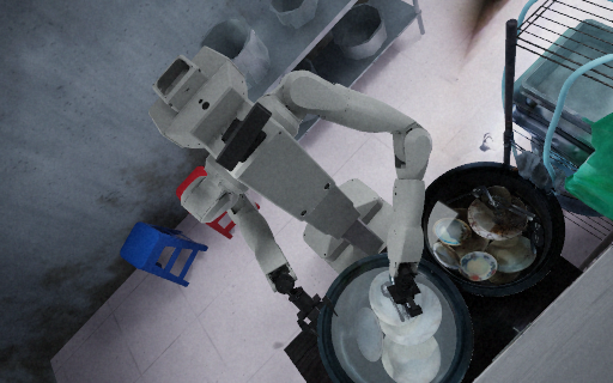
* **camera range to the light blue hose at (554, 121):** 1.0 m
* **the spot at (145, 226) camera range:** 2.8 m
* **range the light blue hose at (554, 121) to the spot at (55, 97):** 2.2 m
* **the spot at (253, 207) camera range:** 1.6 m
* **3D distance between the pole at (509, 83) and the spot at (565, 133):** 0.3 m
